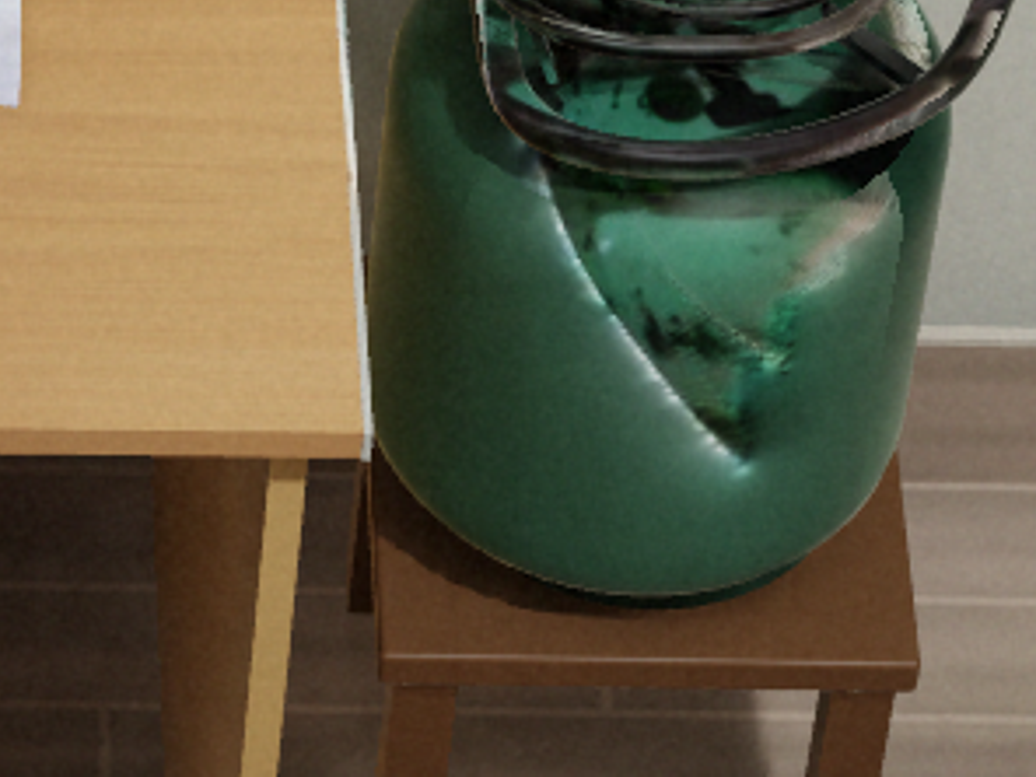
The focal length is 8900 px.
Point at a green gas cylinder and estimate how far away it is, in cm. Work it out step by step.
Position in the image: (568, 96)
Opposite edges: (385, 98), (937, 216)
Span in pixels = sqrt((937 - 385)^2 + (216 - 98)^2) = 564 px
Actual span ≈ 29.6 cm
Distance = focal length * actual span / span in pixels = 8900 * 29.6 / 564 = 467.1 cm
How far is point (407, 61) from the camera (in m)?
4.679
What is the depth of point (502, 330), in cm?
466.1
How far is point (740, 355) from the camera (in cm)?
463.9
